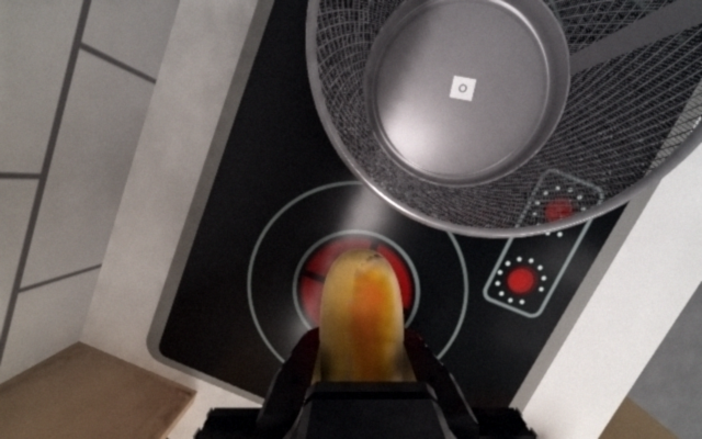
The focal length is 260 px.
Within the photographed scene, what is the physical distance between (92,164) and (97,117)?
0.022 m

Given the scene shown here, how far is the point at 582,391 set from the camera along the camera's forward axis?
0.148 m

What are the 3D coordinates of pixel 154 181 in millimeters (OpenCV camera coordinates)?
(-107, -21, 144)

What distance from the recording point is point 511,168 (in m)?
0.124

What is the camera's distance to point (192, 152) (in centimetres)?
14.1

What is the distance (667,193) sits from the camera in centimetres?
13.2

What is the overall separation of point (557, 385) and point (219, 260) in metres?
0.200

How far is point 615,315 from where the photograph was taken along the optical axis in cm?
14.1

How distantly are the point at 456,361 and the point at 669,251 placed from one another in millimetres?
122

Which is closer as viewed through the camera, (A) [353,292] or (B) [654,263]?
(A) [353,292]

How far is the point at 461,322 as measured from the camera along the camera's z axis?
143 mm

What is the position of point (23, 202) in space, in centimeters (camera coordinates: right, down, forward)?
(-12.8, -0.7, 10.4)

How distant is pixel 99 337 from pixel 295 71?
191 mm

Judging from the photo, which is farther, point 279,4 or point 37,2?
point 279,4

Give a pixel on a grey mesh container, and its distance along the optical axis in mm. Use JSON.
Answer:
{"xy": [488, 75], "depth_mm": 124}

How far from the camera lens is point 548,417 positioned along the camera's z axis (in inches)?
5.94

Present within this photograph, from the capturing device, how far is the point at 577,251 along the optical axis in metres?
0.135

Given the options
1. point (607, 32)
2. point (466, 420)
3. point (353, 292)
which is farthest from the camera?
point (607, 32)
